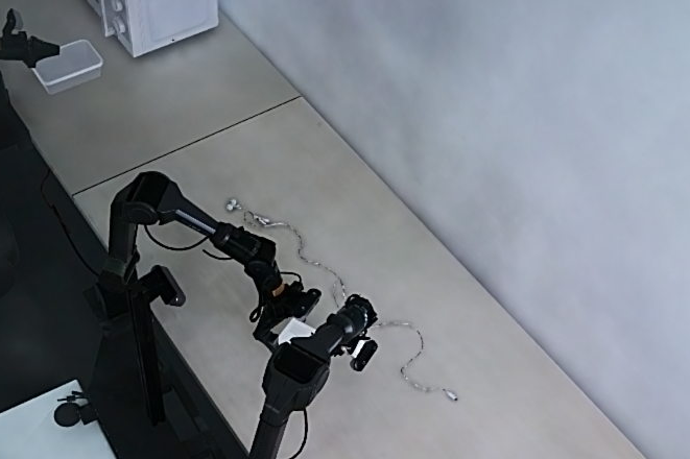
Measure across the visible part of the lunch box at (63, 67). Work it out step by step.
True size ≈ 18.1 cm
Opposite edges: (37, 77), (99, 54)
Size in the image = √((99 - 37)² + (77 - 54)²) = 66 px
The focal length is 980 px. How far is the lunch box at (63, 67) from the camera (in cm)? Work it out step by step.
Distance from the camera = focal length · true size / size in the image = 980 · 18.1 / 66 = 268.8 cm
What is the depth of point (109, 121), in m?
2.612
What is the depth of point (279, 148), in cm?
258.2
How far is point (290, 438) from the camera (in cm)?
205.9
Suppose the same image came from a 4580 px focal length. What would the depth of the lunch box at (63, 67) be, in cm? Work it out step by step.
Distance from the camera = focal length · true size / size in the image = 4580 · 18.1 / 66 = 1256.0 cm
